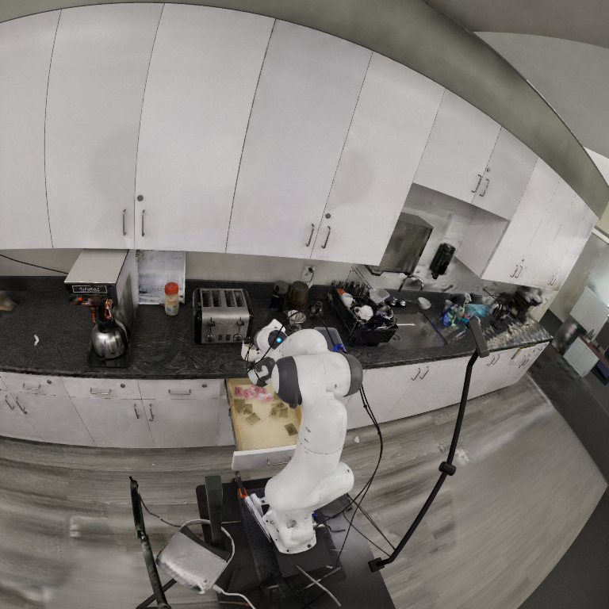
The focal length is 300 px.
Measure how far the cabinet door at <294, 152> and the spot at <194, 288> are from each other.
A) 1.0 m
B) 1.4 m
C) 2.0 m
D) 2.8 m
A
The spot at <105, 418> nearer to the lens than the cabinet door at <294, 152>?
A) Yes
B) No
B
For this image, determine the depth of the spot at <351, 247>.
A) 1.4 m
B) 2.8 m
A
